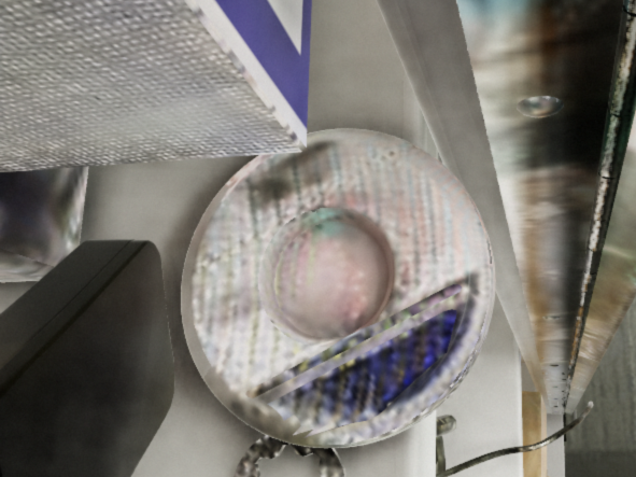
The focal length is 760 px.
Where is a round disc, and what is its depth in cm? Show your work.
Location: (321, 354)
Endpoints: (191, 355), (484, 225)
Size in the image = √((484 - 191)² + (355 - 225)²) = 321 px
Real size ≈ 4.3 cm
Distance from the camera = focal length × real size / size in the image = 760 × 4.3 / 321 = 10.2 cm
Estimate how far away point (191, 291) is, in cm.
10.6
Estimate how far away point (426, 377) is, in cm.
9.7
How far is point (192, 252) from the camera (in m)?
0.108
